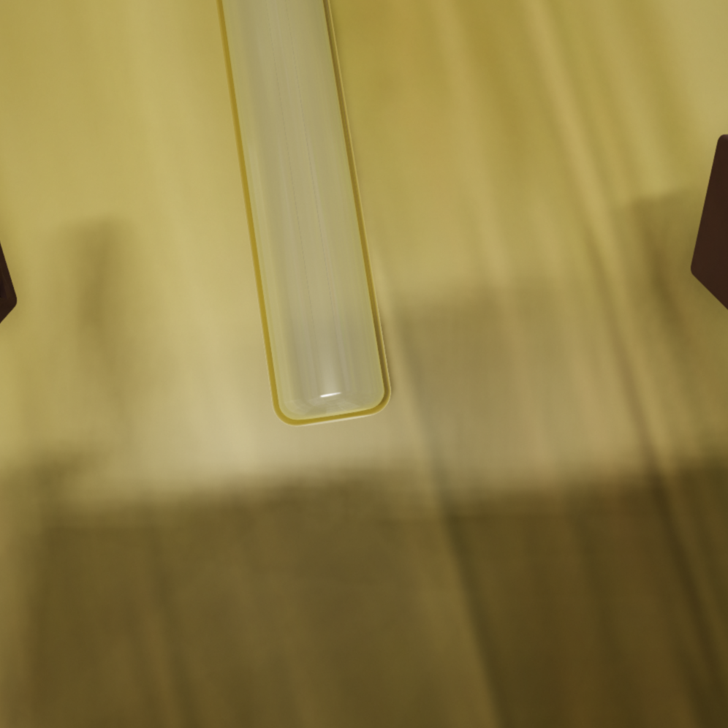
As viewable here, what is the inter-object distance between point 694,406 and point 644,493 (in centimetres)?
1.8

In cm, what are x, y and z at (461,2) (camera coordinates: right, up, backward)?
(1.8, 6.8, -13.3)

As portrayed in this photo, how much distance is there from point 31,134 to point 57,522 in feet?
0.235

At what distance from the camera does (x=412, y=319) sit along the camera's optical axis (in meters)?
0.127

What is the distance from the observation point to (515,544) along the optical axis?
0.123m

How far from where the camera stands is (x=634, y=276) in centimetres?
12.7

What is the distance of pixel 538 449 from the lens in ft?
0.408

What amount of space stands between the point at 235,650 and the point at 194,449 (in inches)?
1.39

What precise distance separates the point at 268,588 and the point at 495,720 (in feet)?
0.145

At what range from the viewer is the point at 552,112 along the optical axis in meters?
0.130

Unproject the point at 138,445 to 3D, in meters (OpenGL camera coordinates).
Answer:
(-0.040, -0.014, -0.126)

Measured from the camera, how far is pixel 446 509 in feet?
0.406

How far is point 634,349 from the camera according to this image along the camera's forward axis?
12.6 cm

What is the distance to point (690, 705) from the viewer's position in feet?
0.392
